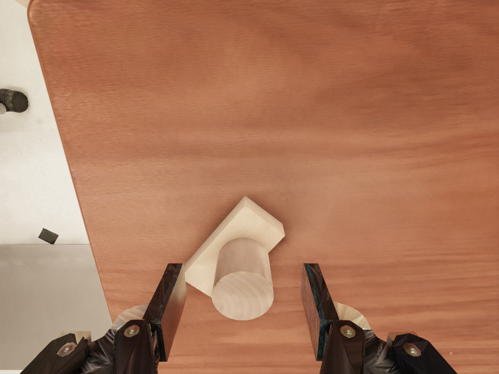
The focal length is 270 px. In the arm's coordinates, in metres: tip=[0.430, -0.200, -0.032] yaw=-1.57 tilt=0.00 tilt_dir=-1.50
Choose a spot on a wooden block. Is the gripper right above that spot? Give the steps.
Wooden block: at (250, 217)
Going straight down, the gripper lands at: (244, 259)
Gap right in the image ≈ 0.004 m
Gap up in the image ≈ 0.026 m
Image right, in the arm's axes = (cos(yaw), sin(yaw)) = (cos(-1.57), sin(-1.57)) = (0.001, -1.000)
Image up, in the arm's axes = (-sin(yaw), cos(yaw)) = (1.000, 0.001)
Move = gap right * image right + gap up * image up = 0.004 * (0.001, -1.000) + 0.026 * (1.000, 0.001) = (0.026, -0.004) m
New position = tip + move = (0.430, -0.200) + (0.026, -0.004) = (0.456, -0.204) m
Distance to move = sqrt(0.026^2 + (-0.004)^2) = 0.026 m
Lined up (within 0.02 m)? 0.026 >= 0.02, so no
